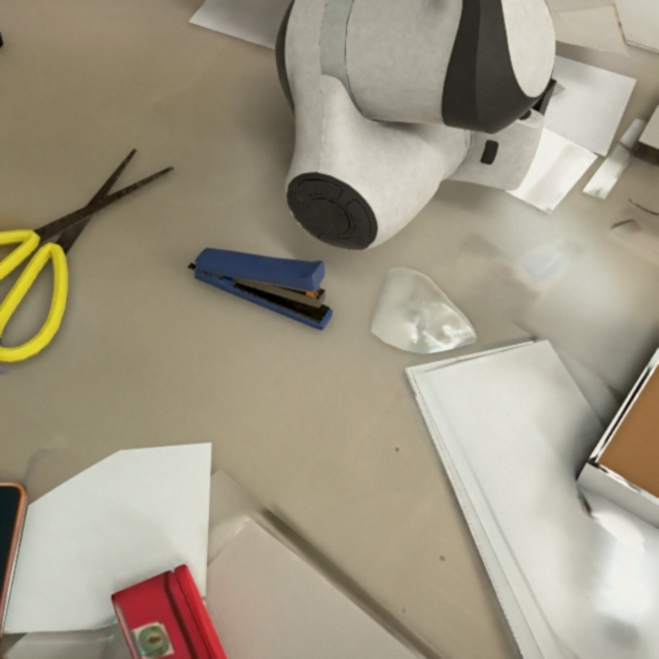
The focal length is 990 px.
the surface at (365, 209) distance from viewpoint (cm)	64.6
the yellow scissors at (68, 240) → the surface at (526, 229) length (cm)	39.3
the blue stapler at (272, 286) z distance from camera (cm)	77.8
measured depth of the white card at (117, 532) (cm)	66.7
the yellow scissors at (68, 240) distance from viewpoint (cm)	82.4
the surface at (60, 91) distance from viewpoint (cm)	94.4
